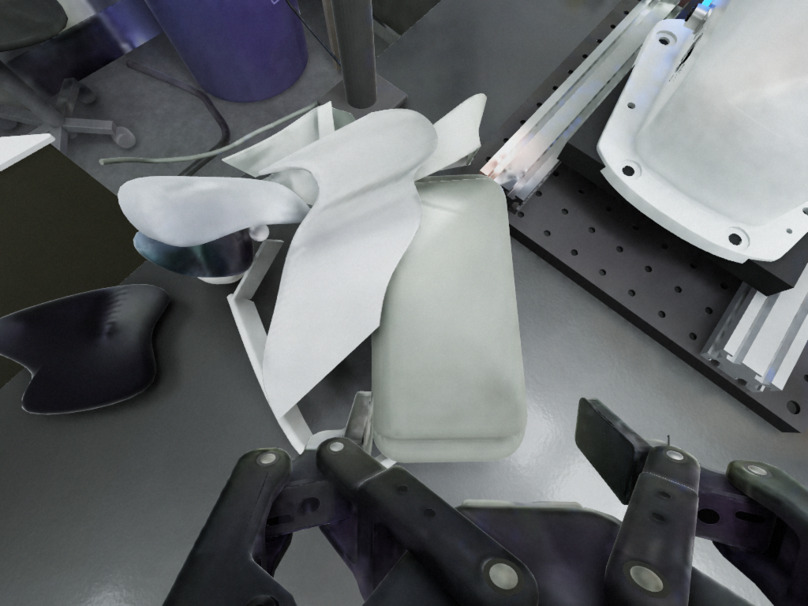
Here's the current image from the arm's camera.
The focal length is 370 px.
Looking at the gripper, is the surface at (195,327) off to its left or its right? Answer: left
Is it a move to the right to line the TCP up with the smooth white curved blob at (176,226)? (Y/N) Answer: N
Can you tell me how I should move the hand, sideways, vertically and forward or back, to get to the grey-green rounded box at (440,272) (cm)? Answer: left by 1.0, then up by 5.3, then forward by 4.5
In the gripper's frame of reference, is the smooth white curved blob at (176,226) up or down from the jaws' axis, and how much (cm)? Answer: up by 7.7
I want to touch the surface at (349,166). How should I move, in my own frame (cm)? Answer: left by 5.6, then up by 10.6, then forward by 3.5
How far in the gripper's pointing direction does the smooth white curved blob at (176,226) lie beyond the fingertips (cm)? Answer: 0.5
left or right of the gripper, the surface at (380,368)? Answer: left
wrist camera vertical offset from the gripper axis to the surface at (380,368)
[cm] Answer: up by 0.4
